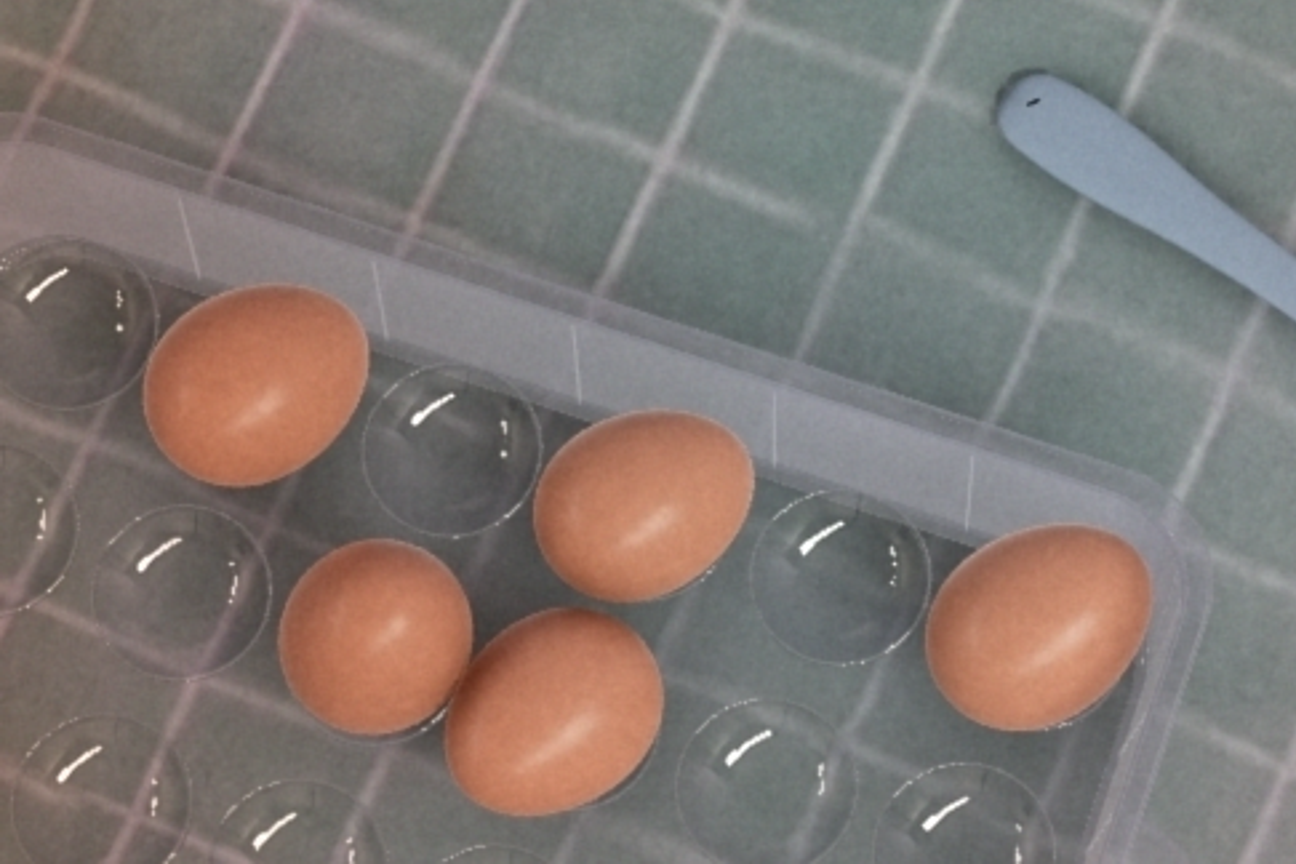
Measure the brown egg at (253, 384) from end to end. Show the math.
Actual size ≈ 5.1 cm
Opposite edges: (144, 384), (365, 384)
Size in pixels = 365 - 144 = 221 px
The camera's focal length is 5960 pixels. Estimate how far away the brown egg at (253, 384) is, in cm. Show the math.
Distance = focal length * actual size / size in pixels = 5960 * 5.1 / 221 = 137.5 cm
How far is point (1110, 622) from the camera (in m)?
1.331
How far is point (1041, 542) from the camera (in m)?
1.336
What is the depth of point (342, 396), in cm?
136.1
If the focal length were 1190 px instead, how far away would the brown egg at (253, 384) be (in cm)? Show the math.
Distance = focal length * actual size / size in pixels = 1190 * 5.1 / 221 = 27.5 cm
